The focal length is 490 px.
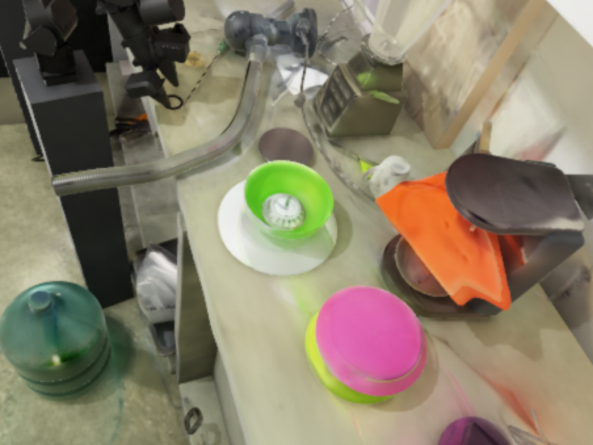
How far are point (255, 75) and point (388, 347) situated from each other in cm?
64.0

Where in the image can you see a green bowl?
(253, 189)

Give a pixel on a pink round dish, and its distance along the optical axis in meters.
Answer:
[349, 324], 0.735 meters

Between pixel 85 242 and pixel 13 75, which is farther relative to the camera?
pixel 13 75

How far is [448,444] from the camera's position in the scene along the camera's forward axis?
2.322 feet

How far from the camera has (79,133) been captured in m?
1.06

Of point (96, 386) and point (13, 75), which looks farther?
point (13, 75)

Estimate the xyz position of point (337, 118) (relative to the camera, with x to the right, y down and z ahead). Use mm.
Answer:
(86, -217, 1019)

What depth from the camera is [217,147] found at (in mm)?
928

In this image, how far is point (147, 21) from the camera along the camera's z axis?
2.798ft

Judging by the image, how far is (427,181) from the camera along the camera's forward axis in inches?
33.36

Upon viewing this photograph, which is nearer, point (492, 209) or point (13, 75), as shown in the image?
point (492, 209)

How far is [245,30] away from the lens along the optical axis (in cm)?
109.8

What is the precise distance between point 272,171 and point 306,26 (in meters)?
0.40

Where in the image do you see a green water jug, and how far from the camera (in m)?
(72, 366), 1.319 m

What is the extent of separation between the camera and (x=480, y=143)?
830 mm

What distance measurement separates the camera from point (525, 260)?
717mm

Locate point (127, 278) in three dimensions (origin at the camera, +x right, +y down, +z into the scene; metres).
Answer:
(-0.577, 0.193, 1.651)

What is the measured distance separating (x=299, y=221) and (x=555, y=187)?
0.41m

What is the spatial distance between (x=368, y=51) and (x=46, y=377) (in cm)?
117.2
